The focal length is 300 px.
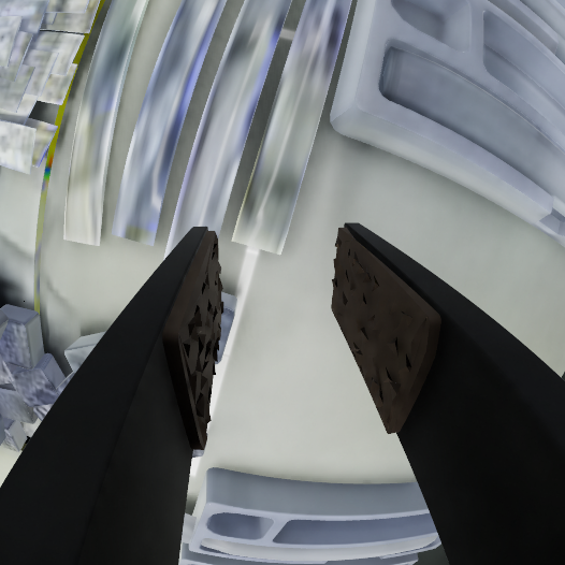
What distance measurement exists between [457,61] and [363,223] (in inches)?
3.25

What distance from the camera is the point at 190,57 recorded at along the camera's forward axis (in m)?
0.094

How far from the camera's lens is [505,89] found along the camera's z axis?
0.086m

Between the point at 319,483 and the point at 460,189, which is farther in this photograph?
the point at 319,483

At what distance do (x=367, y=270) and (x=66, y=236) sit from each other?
0.132 meters

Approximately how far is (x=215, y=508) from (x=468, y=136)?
0.224 m

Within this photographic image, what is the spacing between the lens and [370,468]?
172mm

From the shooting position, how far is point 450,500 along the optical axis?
2.9 centimetres

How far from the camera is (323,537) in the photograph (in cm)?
16.9

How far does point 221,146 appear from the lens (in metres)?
0.106

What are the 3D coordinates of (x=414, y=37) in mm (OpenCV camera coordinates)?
(53, -91, 80)

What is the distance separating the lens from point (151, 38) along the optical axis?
0.310 ft

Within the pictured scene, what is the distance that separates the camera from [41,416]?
5.03 inches

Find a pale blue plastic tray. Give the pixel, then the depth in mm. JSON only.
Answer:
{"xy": [245, 508], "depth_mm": 141}

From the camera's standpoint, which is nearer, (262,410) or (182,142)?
(182,142)

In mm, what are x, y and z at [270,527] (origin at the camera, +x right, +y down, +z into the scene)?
(-3, 160, 150)

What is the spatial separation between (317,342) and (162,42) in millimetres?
158
